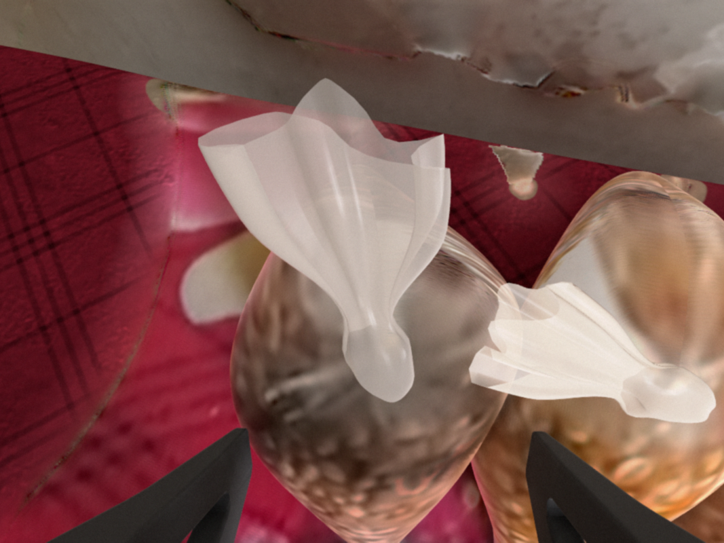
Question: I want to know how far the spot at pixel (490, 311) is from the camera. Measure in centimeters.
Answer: About 10.6 centimeters

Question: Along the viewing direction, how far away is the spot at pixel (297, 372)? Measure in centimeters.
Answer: About 10.1 centimeters

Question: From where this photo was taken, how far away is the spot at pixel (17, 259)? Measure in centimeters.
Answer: About 20.4 centimeters

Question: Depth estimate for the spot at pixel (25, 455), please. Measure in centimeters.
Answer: About 17.6 centimeters

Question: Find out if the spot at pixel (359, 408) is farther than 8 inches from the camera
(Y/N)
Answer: N

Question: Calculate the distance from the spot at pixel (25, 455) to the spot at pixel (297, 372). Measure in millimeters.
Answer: About 144 millimeters

